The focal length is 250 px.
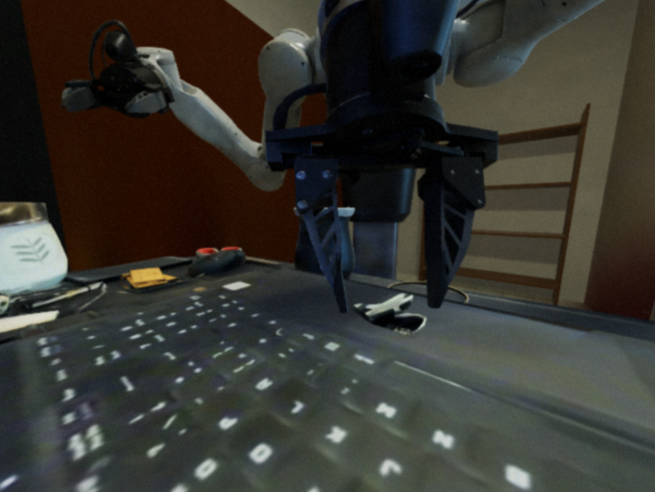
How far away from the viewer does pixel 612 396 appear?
0.297 feet

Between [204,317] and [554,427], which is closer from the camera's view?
[554,427]

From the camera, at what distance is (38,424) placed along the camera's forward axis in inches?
3.36

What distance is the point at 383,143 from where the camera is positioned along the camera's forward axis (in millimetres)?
153

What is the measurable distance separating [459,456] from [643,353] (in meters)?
0.124

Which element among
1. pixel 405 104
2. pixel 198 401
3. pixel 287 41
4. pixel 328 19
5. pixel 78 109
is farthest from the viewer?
pixel 287 41

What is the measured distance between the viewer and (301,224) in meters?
0.330

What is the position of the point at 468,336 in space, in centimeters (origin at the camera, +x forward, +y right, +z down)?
(13.6, 7.8, 5.0)

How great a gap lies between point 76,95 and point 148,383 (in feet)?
1.732

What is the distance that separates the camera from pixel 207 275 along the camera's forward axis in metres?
0.368

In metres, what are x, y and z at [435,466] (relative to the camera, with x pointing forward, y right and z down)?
(0.067, 0.030, 0.062)

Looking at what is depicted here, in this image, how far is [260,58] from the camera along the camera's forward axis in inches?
20.72

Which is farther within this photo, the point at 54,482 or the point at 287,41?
the point at 287,41

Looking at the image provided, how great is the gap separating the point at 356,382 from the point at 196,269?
0.330m

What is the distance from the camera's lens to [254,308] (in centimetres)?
18.0

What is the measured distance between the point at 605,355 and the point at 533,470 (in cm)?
9.2

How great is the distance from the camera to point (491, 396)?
3.62 inches
